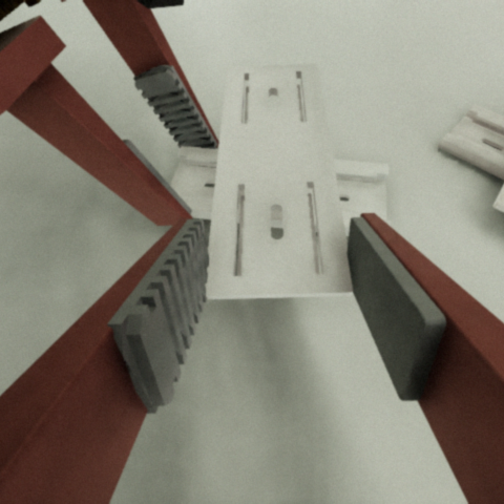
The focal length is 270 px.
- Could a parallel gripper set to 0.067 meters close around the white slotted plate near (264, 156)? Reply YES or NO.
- YES
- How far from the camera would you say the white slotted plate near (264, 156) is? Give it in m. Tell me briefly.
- Depth: 0.096 meters.
